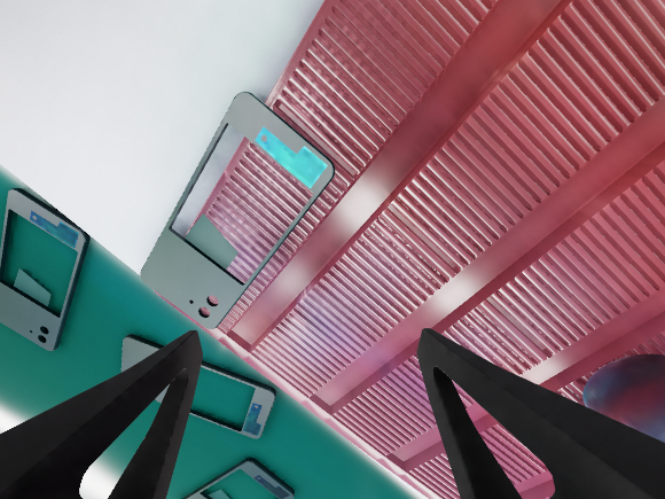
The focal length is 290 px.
Q: Which way must you shift to be aligned with point 574,279: left or right?
A: right
Q: For point 333,470, what's the left/right correction for the gripper, in mm?
A: 30 mm right
Q: After going 110 mm forward, am I still short of point 574,279? Answer yes or no.
A: no
Q: Ignoring left-right and up-down, how far ahead of the fingers along the approach axis is point 333,470, in mm?
A: roughly 77 mm
